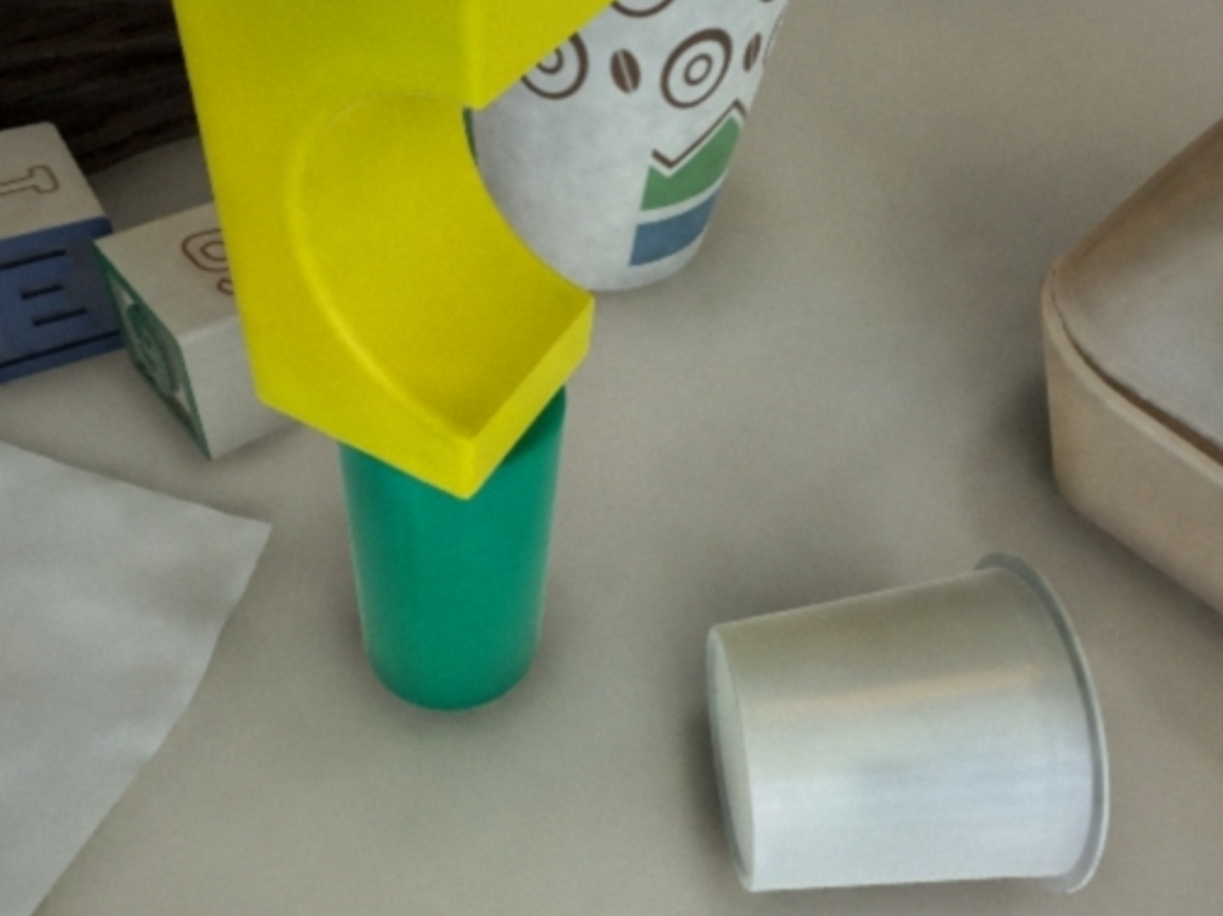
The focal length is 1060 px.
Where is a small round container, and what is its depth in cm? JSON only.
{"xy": [944, 775], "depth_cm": 13.4}
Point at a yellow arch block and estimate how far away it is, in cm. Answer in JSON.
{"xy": [439, 386], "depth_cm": 11.4}
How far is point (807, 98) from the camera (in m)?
0.304
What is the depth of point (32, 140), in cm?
19.1
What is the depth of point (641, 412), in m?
0.216
